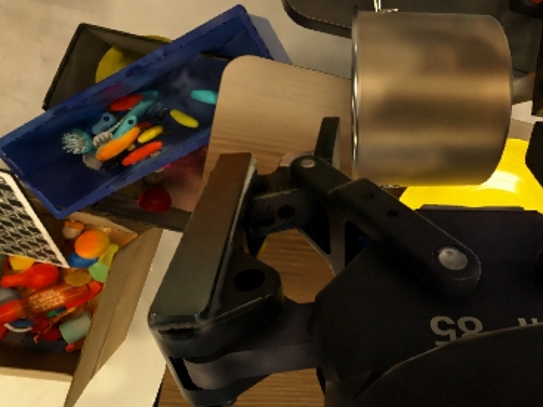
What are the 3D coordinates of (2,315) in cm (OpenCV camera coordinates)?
(-42.9, 18.0, 79.2)

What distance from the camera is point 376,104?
139 millimetres

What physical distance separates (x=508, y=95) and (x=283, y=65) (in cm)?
14.0

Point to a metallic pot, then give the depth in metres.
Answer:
[412,80], 0.134 metres

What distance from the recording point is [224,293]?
0.077 meters

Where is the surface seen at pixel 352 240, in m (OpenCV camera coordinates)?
(0.024, 0.010, 0.101)

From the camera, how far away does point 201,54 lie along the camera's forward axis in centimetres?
63.6

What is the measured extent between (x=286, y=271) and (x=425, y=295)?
0.172 meters

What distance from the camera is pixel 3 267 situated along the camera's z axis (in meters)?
0.857

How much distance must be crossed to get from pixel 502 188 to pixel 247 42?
1.706 feet

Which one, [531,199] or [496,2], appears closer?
[496,2]

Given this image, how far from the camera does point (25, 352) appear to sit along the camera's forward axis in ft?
2.886

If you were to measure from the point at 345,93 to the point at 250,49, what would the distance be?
453 millimetres

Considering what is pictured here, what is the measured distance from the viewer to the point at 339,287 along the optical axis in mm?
78

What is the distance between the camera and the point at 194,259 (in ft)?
0.271

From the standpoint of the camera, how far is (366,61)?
138 mm

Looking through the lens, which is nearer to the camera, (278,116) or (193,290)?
(193,290)

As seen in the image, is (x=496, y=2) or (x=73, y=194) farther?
(x=73, y=194)
